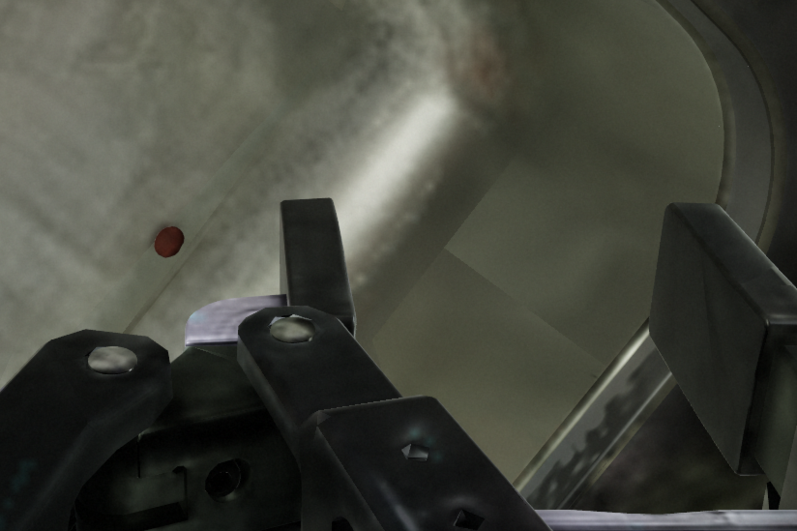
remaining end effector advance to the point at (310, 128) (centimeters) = 17.1
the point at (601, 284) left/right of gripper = right
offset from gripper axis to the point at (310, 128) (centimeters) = 1.9 left, then 3.7 down
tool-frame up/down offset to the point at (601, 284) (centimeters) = 4.2 down
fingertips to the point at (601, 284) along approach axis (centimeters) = 7.6
